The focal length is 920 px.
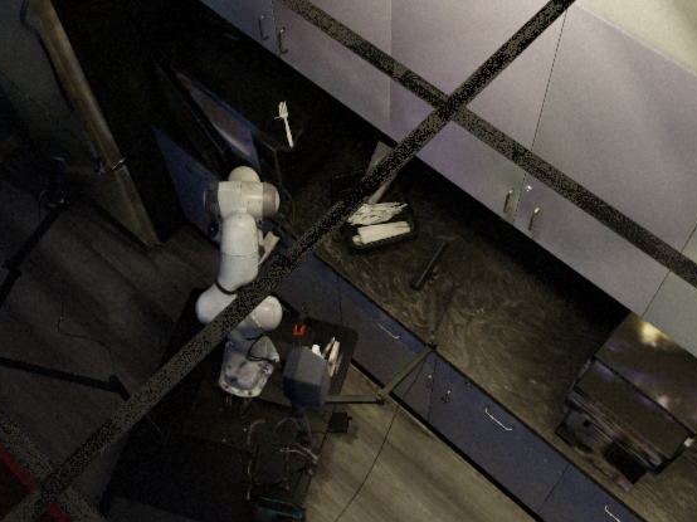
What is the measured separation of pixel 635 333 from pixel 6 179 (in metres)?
3.105

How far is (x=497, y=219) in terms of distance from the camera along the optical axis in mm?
3184

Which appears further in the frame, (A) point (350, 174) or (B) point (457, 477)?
(B) point (457, 477)

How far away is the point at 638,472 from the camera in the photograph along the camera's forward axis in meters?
2.629

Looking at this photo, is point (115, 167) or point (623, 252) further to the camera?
point (115, 167)

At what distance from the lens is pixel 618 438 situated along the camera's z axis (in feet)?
8.214

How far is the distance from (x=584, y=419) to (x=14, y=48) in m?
2.322

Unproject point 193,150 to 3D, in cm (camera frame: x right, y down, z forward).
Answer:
(-57.3, -40.8, 336.7)

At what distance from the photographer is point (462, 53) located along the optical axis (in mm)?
2242

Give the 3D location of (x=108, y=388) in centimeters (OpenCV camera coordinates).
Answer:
(-66.8, 35.4, 254.3)

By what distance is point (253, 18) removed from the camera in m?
2.906

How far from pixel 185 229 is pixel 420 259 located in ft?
4.841

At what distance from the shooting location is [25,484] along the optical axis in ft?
12.057

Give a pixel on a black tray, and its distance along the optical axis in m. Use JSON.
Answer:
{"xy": [408, 213], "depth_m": 3.128}

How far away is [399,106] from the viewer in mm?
2637

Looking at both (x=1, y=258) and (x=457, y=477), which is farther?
(x=1, y=258)

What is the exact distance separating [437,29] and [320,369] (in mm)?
880

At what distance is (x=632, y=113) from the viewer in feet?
6.427
